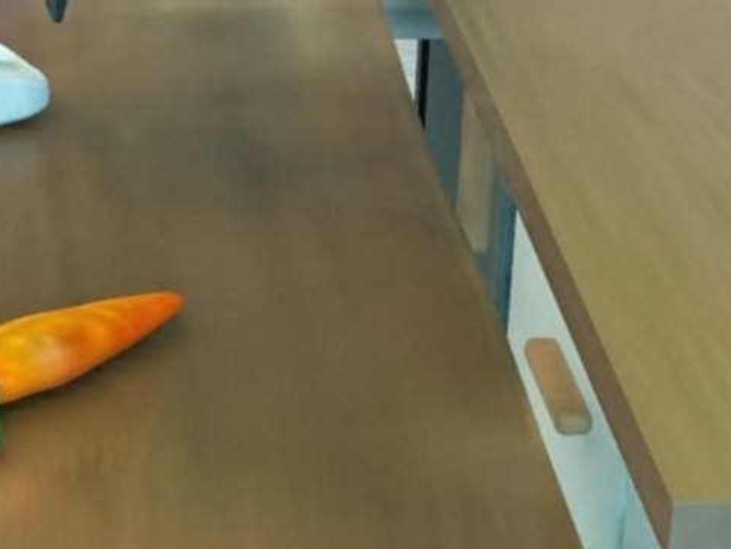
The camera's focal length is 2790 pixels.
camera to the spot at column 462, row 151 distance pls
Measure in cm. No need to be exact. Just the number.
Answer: 169
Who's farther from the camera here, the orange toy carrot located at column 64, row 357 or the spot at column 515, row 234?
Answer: spot at column 515, row 234
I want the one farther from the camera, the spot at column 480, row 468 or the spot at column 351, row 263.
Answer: spot at column 351, row 263
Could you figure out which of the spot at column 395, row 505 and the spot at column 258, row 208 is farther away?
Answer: spot at column 258, row 208
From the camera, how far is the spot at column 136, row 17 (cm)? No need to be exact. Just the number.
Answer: 128
